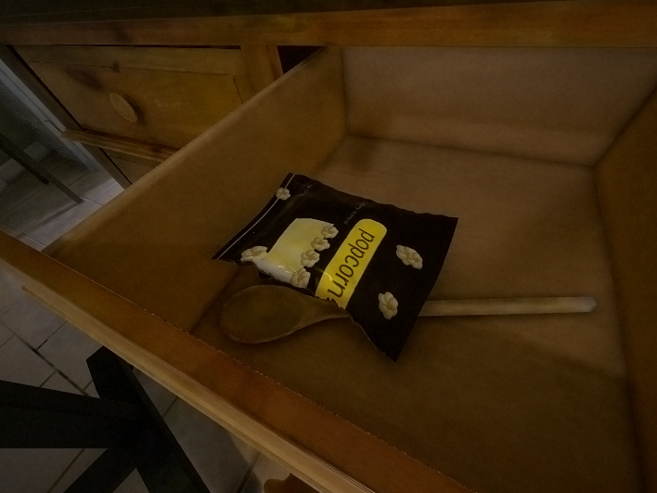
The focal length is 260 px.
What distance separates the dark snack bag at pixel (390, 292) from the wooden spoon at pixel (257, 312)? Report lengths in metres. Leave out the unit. 0.120
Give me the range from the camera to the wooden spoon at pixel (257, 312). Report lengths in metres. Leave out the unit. 0.234
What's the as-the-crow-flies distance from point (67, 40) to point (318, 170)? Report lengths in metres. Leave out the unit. 0.421
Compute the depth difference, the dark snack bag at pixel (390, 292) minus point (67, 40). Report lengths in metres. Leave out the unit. -0.205
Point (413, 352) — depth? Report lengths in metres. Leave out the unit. 0.203
